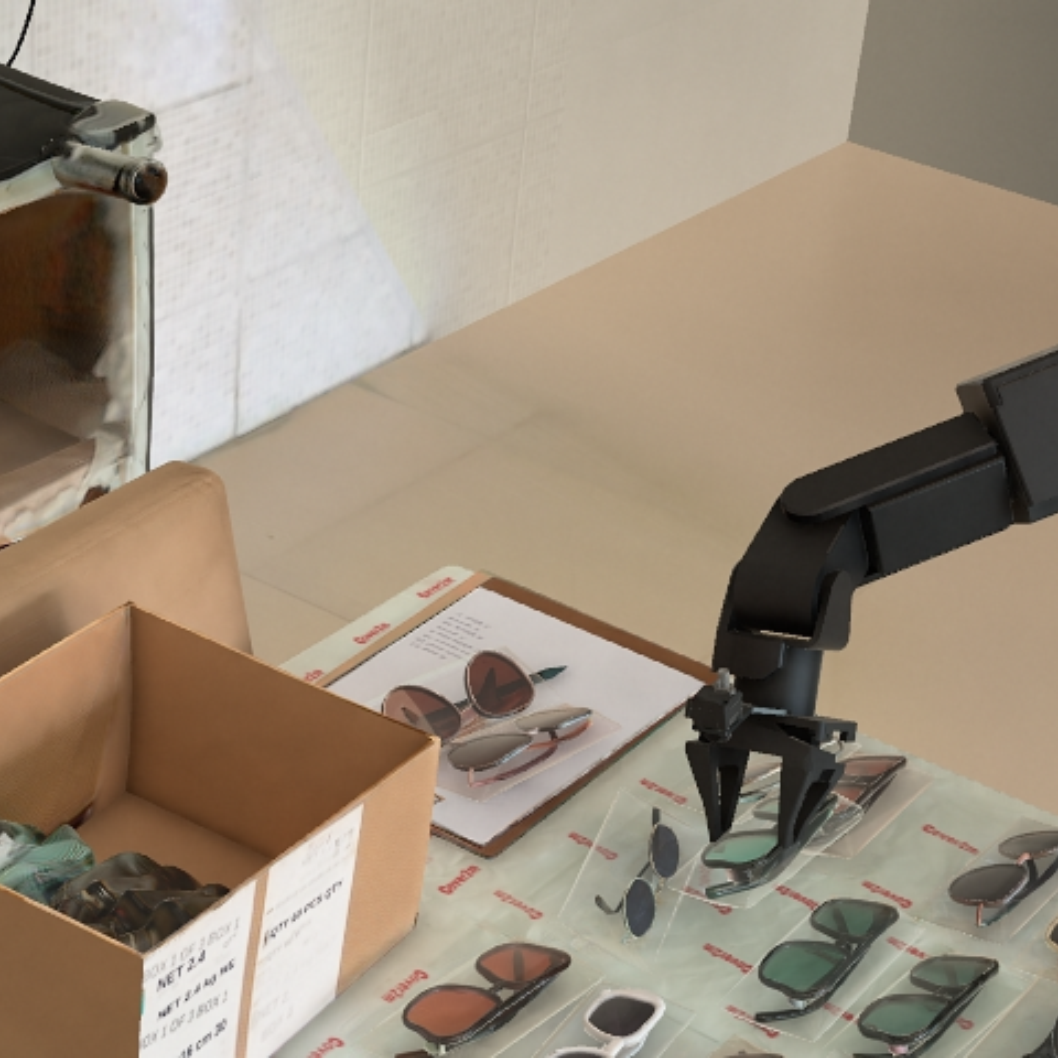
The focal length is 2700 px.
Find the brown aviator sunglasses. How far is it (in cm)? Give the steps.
Pixel: (455, 693)
Endpoints: (449, 663), (474, 731)
Size in the image = √((474 − 449)² + (731 − 663)²) = 72 px
True size ≈ 5.7 cm
Distance from the camera = focal length × true size / size in the image = 2700 × 5.7 / 72 = 213.8 cm
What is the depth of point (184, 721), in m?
1.870
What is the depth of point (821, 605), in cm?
178.3
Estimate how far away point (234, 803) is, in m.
1.872
